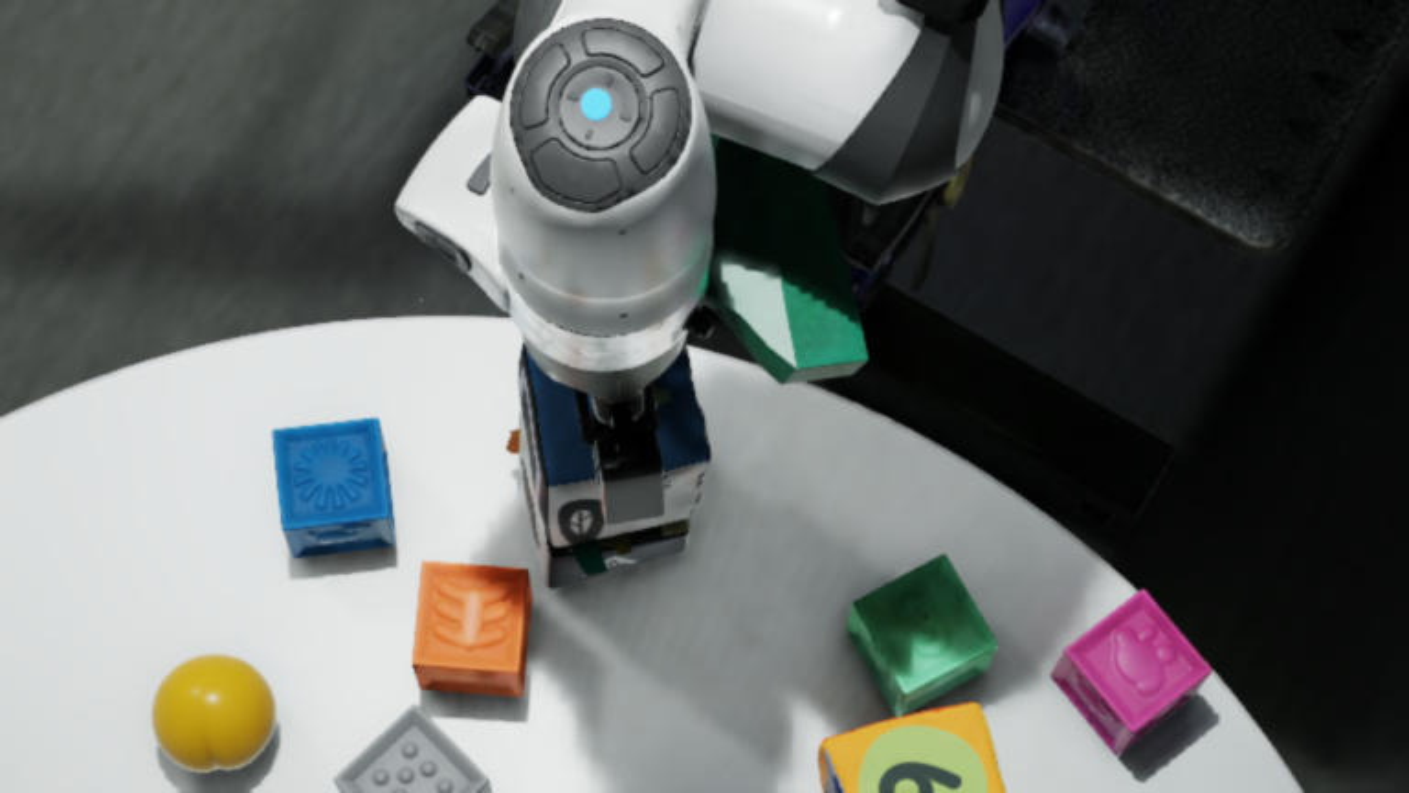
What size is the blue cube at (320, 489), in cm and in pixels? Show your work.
True span: about 5.6 cm
Endpoints: (279, 494), (390, 481)
Span in the image = sqrt((390 - 279)^2 + (494 - 481)^2) = 112 px
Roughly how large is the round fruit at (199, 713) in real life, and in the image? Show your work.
True span: about 6.1 cm
Endpoints: (150, 720), (275, 704)
Span in the image = sqrt((275 - 150)^2 + (720 - 704)^2) = 126 px
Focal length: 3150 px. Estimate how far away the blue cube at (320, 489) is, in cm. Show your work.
Distance = focal length * true span / span in the image = 3150 * 5.6 / 112 = 157.5 cm
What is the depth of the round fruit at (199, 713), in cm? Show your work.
Distance = focal length * true span / span in the image = 3150 * 6.1 / 126 = 152.5 cm
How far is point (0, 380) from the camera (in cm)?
243.1
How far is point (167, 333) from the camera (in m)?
2.446
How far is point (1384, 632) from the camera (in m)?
2.388
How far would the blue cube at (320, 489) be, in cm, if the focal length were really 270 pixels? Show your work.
Distance = focal length * true span / span in the image = 270 * 5.6 / 112 = 13.5 cm
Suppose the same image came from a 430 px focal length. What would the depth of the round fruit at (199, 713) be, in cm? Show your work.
Distance = focal length * true span / span in the image = 430 * 6.1 / 126 = 20.8 cm
